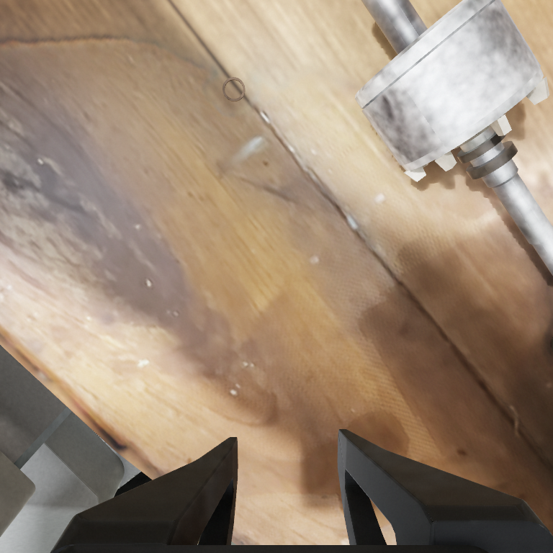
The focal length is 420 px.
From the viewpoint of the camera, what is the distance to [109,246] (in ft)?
0.593

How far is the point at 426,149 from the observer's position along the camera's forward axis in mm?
140

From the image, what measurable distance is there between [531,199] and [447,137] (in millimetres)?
47

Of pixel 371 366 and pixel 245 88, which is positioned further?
pixel 371 366

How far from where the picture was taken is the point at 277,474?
0.204 metres

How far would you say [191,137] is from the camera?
0.174 m

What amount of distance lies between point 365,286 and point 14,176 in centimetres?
15.7

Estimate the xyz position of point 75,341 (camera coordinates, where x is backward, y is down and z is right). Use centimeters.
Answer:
(-18.8, 2.9, -9.0)

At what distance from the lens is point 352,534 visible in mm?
119

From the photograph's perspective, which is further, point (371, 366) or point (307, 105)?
point (371, 366)

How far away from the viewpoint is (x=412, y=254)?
0.187 meters

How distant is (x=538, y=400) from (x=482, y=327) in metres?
0.048

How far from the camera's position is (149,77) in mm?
169

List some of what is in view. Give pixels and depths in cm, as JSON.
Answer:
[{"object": "silver motor rotor", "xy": [412, 93], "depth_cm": 13.1}]

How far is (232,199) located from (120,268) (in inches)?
2.27

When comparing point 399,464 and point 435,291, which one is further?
point 435,291

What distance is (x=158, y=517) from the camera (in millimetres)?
71

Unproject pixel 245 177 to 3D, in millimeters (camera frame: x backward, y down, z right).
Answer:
(-178, -42, -13)
